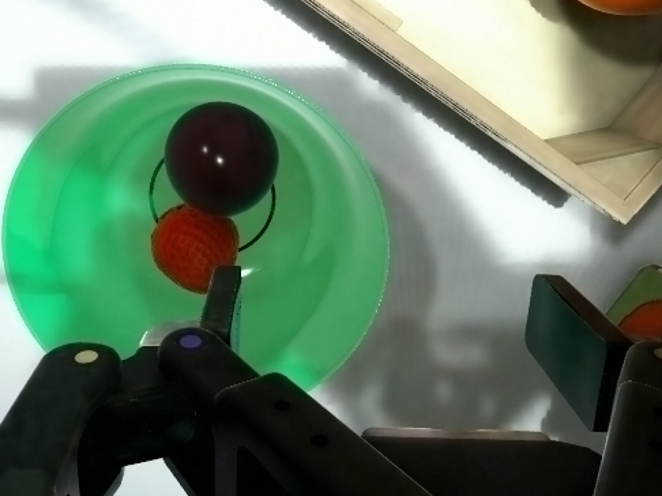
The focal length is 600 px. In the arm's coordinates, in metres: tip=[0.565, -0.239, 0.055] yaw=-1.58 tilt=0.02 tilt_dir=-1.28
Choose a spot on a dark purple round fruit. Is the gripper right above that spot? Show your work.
Dark purple round fruit: at (219, 145)
Spot straight below the gripper: (334, 182)
Error right in the image ≈ -0.051 m
Error up in the image ≈ 0.020 m
Image right, in the arm's axes = (cos(yaw), sin(yaw)) = (cos(-1.58), sin(-1.58)) = (-0.009, -1.000)
Image up, in the arm's axes = (-sin(yaw), cos(yaw)) = (1.000, -0.009)
Move = error right × image right + error up × image up = -0.051 × (-0.009, -1.000) + 0.020 × (1.000, -0.009) = (0.020, 0.051) m
New position = tip + move = (0.565, -0.239) + (0.020, 0.051) = (0.585, -0.188) m
Length of the move = √(0.020² + 0.051²) = 0.055 m
Lined up (within 0.02 m)? 0.055 ≥ 0.02, so no
